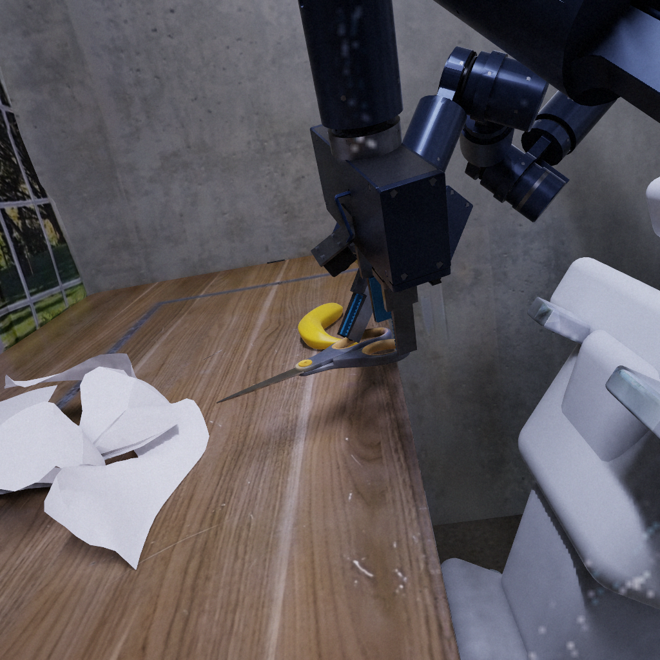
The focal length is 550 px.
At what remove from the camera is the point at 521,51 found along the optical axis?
0.760ft

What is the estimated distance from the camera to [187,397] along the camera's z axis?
72.2 centimetres

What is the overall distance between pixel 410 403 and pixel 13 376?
3.202 feet

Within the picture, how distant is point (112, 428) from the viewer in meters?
0.580

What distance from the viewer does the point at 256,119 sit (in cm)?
130.7

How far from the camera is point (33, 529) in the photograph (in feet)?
1.666

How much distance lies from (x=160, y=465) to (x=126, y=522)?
97 mm

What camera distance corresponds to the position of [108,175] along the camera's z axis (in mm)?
1360

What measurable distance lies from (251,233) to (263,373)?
71.9 centimetres

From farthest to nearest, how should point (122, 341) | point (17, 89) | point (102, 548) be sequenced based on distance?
point (17, 89) > point (122, 341) > point (102, 548)

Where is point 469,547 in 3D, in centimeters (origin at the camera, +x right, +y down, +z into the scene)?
(39.2, 61.1, 155.8)

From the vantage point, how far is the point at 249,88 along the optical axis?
4.216 feet

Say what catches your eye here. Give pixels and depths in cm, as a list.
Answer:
- yellow toy banana [319,314]: 85.1 cm
- crumpled white paper [50,441]: 52.7 cm

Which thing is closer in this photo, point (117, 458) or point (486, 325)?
point (117, 458)

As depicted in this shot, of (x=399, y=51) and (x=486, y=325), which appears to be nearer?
(x=399, y=51)

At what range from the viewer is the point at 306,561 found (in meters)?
0.408

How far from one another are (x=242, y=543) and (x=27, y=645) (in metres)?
0.157

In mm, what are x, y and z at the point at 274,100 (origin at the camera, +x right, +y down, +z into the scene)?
(-130, -535, 1292)
